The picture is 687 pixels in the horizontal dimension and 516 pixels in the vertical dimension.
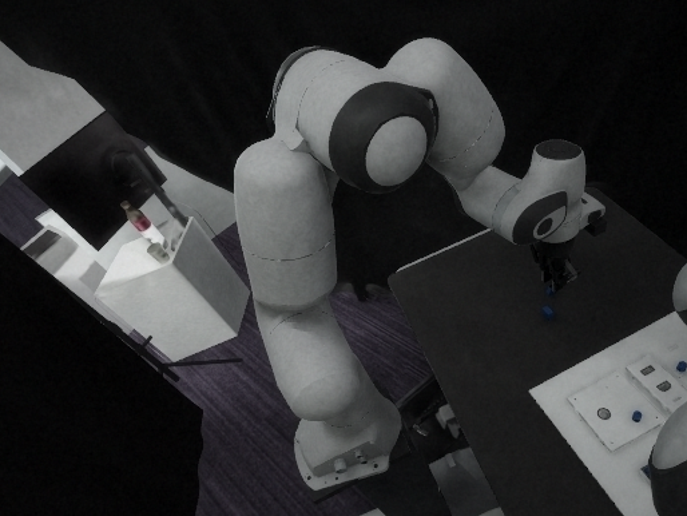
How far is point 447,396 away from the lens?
0.880 m

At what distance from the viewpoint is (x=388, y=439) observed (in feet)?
2.669

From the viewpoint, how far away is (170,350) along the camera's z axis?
2.180 meters

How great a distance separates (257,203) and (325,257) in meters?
0.104

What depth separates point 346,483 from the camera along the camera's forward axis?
813 mm

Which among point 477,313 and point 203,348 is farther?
point 203,348

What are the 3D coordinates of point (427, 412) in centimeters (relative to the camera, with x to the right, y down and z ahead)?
(29.1, 53.8, 151.4)

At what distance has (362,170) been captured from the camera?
407mm

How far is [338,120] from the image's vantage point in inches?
15.86

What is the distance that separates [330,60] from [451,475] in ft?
4.173

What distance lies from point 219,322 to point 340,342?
1.656 metres

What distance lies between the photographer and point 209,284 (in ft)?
6.791

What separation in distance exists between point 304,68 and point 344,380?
36.0cm

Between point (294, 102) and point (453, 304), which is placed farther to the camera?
point (453, 304)

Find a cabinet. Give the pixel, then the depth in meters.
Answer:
[182,306], 2.016 meters

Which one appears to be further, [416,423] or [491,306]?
[416,423]

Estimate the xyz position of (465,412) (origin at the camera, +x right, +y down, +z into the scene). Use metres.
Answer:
(0.239, 0.302, 0.845)

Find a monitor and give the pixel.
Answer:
(88, 161)

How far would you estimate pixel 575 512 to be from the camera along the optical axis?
67.7 centimetres
